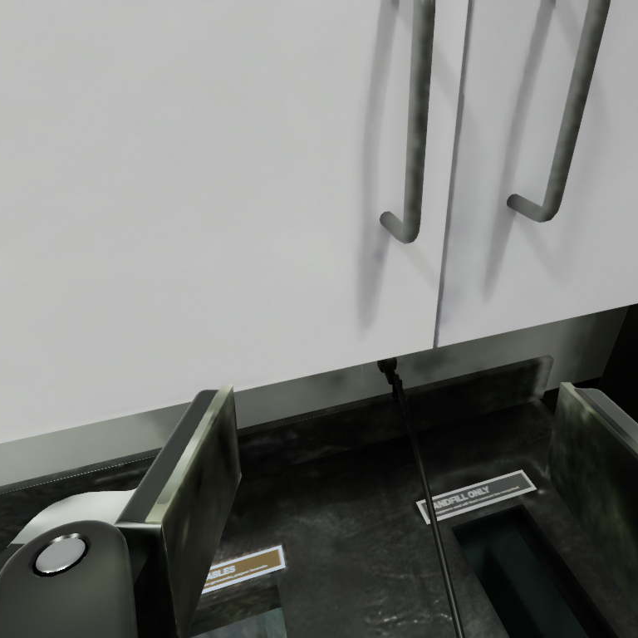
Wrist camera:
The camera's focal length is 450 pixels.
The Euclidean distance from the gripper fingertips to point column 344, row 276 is 0.15 metres.
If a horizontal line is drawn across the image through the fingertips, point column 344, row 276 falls above it.
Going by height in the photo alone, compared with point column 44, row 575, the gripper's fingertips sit higher.
